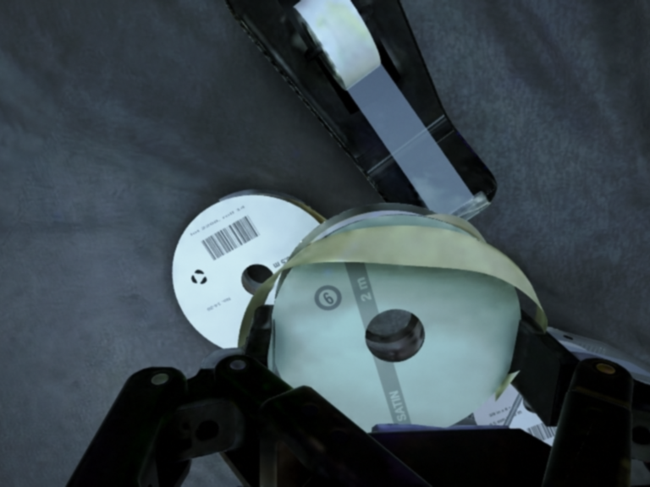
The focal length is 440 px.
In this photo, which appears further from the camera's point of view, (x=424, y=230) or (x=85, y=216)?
(x=85, y=216)

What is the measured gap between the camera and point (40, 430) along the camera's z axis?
0.301 m

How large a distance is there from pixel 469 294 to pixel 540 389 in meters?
0.034

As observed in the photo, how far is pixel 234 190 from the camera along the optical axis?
25.8 cm

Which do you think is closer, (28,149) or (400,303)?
(400,303)

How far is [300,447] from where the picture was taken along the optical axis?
0.082m

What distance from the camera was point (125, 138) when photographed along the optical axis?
25.0 cm

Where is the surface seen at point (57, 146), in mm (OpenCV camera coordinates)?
(-155, -56, 247)

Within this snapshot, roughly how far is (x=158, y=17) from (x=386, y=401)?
0.222 metres

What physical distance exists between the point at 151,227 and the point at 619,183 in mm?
279

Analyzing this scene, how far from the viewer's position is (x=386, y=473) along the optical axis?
7.4cm

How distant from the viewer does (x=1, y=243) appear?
26.3 cm

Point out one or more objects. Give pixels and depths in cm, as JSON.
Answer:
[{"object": "ribbon spool", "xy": [313, 350], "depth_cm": 14.8}, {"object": "tape roll", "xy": [352, 60], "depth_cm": 18.3}]

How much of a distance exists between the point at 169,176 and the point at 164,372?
173 millimetres

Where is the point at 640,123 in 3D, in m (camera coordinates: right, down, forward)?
(0.176, -0.068, 0.254)

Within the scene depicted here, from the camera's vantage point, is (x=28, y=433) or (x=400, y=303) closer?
(x=400, y=303)

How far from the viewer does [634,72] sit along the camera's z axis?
24.4cm

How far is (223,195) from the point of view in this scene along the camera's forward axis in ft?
0.849
